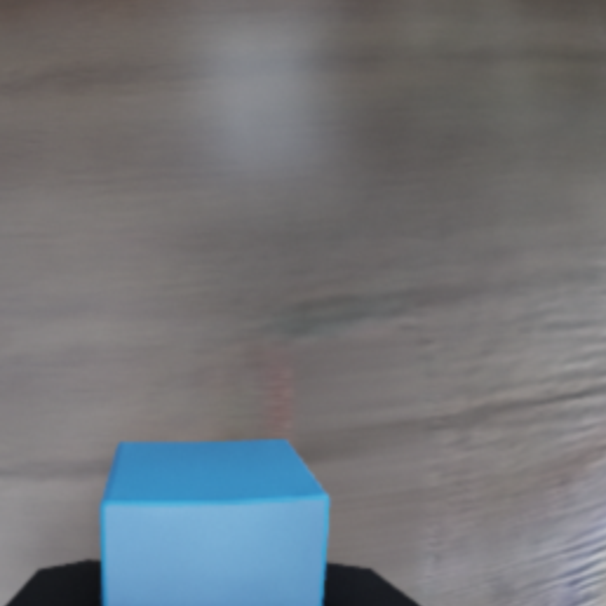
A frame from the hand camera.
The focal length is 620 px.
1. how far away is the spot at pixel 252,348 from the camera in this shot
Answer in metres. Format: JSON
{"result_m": 0.153}
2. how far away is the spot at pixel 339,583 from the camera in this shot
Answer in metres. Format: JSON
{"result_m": 0.089}
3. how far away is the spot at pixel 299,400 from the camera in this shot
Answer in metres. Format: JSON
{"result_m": 0.157}
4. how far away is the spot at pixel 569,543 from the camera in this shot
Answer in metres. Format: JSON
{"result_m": 0.178}
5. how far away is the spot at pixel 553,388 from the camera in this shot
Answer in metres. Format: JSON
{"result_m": 0.172}
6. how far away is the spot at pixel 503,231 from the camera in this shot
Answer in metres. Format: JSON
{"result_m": 0.166}
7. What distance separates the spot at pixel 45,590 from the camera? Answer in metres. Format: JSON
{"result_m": 0.077}
